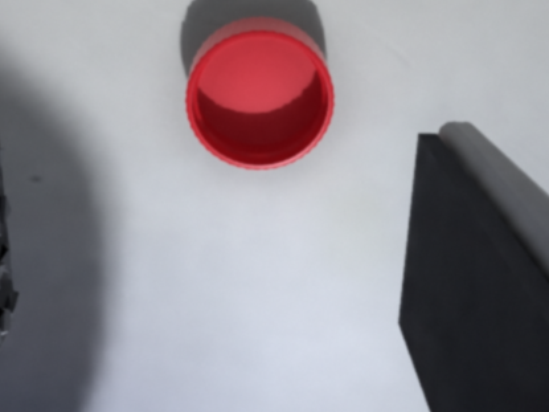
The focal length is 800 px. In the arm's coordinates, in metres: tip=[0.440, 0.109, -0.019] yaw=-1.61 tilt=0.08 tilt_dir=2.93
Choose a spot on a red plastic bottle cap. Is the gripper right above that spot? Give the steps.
Red plastic bottle cap: pixel (245, 76)
Going straight down, the gripper lands at: (222, 43)
Offset right in the image ≈ 0.004 m
Offset up in the image ≈ -0.011 m
Image right, in the arm's axes = (cos(yaw), sin(yaw)) = (cos(-1.61), sin(-1.61)) = (-0.039, -0.999)
Image up, in the arm's axes = (-sin(yaw), cos(yaw)) = (0.999, -0.039)
Move = offset right × image right + offset up × image up = 0.004 × (-0.039, -0.999) + (-0.011) × (0.999, -0.039) = (-0.011, -0.004) m
Target = tip + move = (0.440, 0.109) + (-0.011, -0.004) = (0.429, 0.105) m
Distance to move = √((-0.011)² + (-0.004)²) = 0.012 m
Lined up (within 0.02 m)? 0.012 < 0.02, so yes
